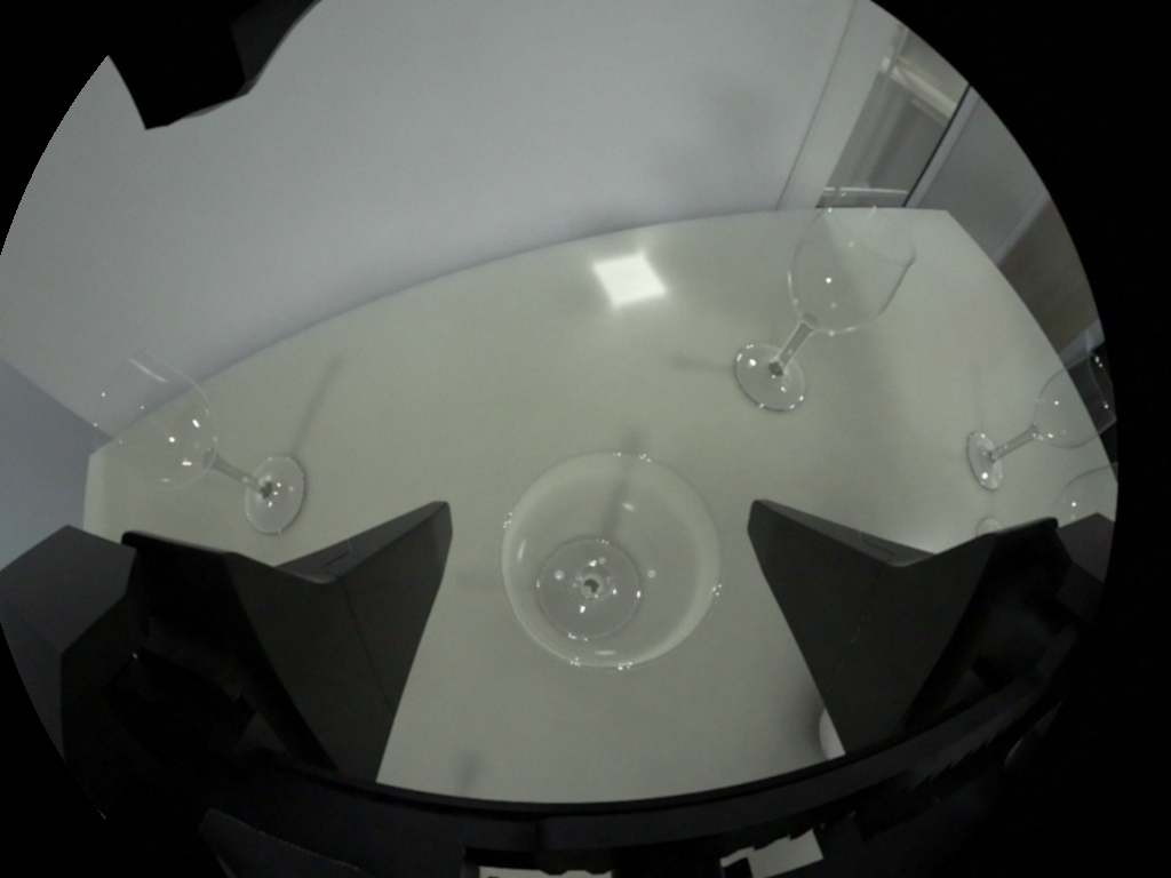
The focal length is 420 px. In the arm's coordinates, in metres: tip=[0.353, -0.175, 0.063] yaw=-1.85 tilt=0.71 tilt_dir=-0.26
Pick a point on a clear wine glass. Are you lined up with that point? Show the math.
Clear wine glass: at (597, 540)
Going straight down, the gripper lands at: (594, 551)
Error right in the picture: about 0.001 m
Error up in the picture: about 0.003 m
Picture right, in the arm's axes = (cos(yaw), sin(yaw)) = (cos(-1.85), sin(-1.85)) = (-0.276, -0.961)
Picture up, in the arm's axes = (-sin(yaw), cos(yaw)) = (0.961, -0.276)
Move = error right * picture right + error up * picture up = 0.001 * (-0.276, -0.961) + 0.003 * (0.961, -0.276) = (0.003, -0.002) m
Goal = tip + move = (0.353, -0.175) + (0.003, -0.002) = (0.356, -0.177) m
Length of the move = sqrt(0.003^2 + (-0.002)^2) = 0.004 m
Lined up (within 0.02 m)? 0.004 < 0.02, so yes
